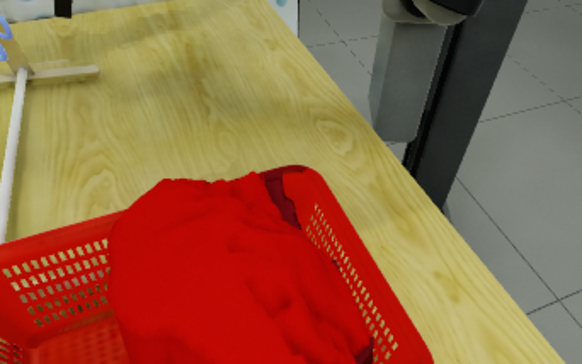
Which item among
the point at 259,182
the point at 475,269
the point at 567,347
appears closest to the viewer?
the point at 259,182

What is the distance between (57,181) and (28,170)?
0.047m

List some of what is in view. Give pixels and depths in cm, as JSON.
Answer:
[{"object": "clothes rack", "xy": [21, 65], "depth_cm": 73.1}]

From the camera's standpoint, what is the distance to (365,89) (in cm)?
201.7

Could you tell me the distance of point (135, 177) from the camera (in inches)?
24.06

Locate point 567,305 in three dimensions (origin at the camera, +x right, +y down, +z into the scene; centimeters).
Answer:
(84.3, 37.6, 127.7)

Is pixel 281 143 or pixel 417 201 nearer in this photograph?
pixel 417 201

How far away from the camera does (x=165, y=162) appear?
63.1 cm

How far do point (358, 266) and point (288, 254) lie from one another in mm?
93

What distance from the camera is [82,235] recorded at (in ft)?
1.382

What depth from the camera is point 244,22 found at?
908 mm

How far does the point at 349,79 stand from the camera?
6.794 feet

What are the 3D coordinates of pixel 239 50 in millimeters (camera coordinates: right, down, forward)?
(-96, -249, 837)

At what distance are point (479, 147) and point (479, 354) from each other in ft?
4.830

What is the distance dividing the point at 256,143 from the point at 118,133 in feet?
0.668

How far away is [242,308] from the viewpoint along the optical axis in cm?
29.6

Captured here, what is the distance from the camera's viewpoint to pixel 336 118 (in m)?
0.704

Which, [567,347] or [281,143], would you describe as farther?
[567,347]
